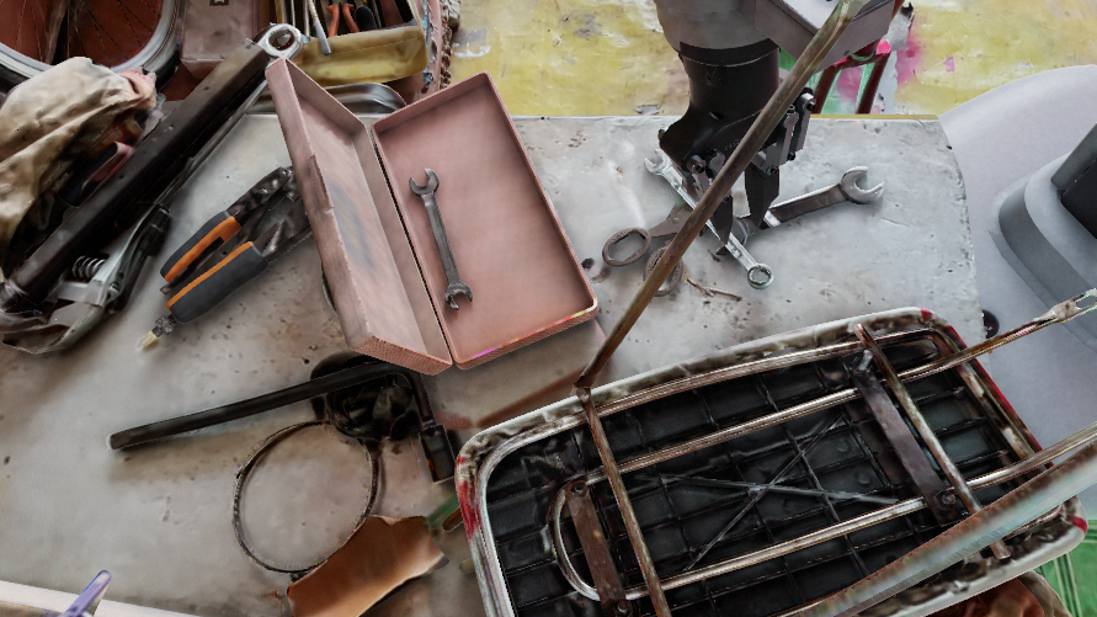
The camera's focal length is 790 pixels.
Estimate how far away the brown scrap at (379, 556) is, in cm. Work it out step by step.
Physical size ~ 10.8 cm
Opposite edges: (290, 609), (428, 528)
Size in the image = sqrt((428 - 290)**2 + (609 - 528)**2) = 160 px
Distance = focal length * physical size / size in the image = 790 * 10.8 / 160 = 53.3 cm
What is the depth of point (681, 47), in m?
0.414
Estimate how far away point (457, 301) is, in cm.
62.3
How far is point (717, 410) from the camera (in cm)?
51.7
